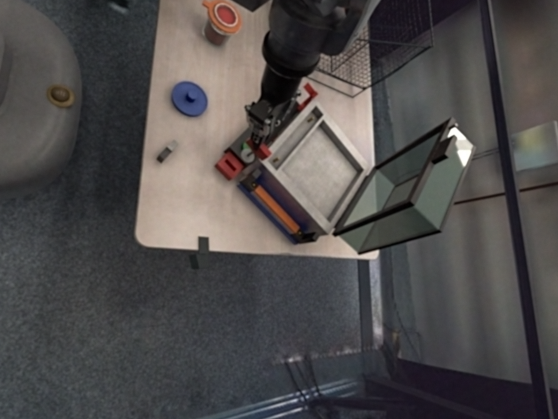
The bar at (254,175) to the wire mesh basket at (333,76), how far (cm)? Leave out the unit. 38.4
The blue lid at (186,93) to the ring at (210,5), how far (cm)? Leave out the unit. 17.6
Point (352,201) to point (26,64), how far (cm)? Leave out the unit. 89.7
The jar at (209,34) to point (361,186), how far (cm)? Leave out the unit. 45.0
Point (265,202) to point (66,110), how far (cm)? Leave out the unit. 64.9
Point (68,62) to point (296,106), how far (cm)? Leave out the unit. 67.2
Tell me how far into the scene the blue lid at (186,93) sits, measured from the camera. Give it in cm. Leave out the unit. 61.1
